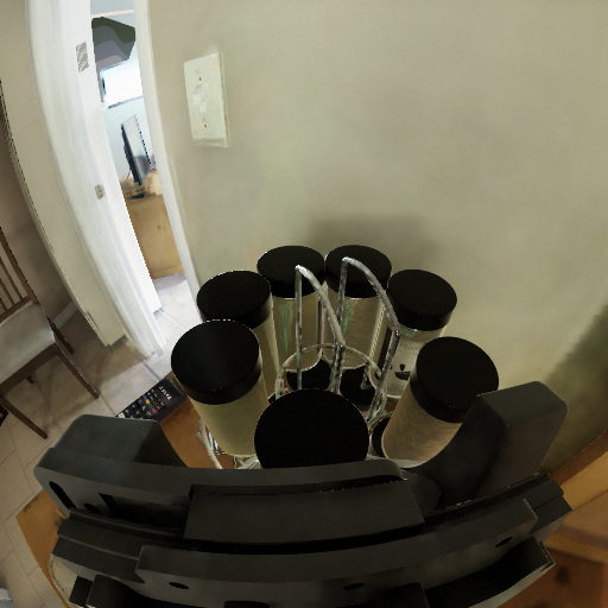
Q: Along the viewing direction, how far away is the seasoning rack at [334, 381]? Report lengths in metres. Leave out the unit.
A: 0.133
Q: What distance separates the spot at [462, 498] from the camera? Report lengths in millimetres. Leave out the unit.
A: 51
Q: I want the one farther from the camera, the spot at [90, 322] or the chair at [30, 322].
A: spot at [90, 322]
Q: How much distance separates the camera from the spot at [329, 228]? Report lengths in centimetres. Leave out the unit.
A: 30.0
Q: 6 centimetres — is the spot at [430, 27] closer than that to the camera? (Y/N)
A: N
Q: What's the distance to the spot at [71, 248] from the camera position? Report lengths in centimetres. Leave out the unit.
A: 110.4
